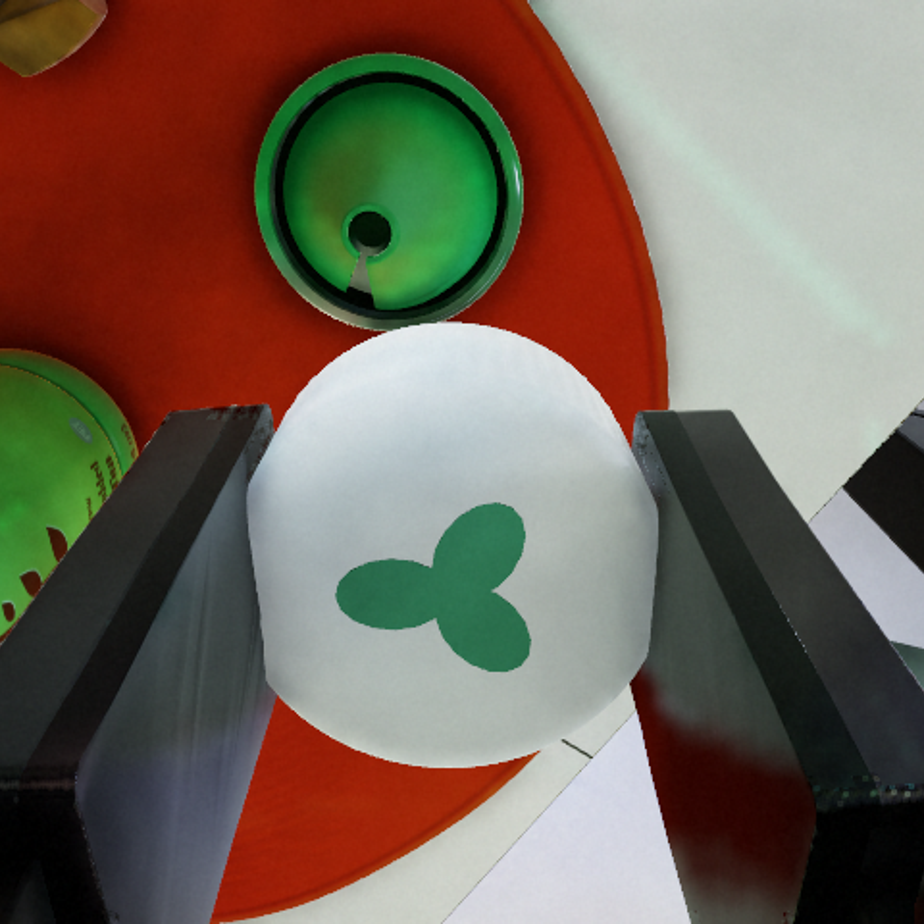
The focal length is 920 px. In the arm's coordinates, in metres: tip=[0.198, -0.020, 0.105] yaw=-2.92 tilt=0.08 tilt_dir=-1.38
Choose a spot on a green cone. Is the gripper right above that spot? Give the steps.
Green cone: pixel (434, 226)
Where the gripper would land: (451, 235)
Gap right in the image: about -0.004 m
Gap up in the image: about 0.004 m
Image right, in the arm's axes = (cos(yaw), sin(yaw)) = (cos(-2.92), sin(-2.92)) = (-0.976, -0.220)
Image up, in the arm's axes = (-sin(yaw), cos(yaw)) = (0.220, -0.976)
Move = gap right * image right + gap up * image up = -0.004 * (-0.976, -0.220) + 0.004 * (0.220, -0.976) = (0.005, -0.003) m
Target = tip + move = (0.198, -0.020) + (0.005, -0.003) = (0.203, -0.023) m
Distance to move = sqrt(0.005^2 + (-0.003)^2) = 0.006 m
Lined up (within 0.02 m)? 0.006 < 0.02, so yes
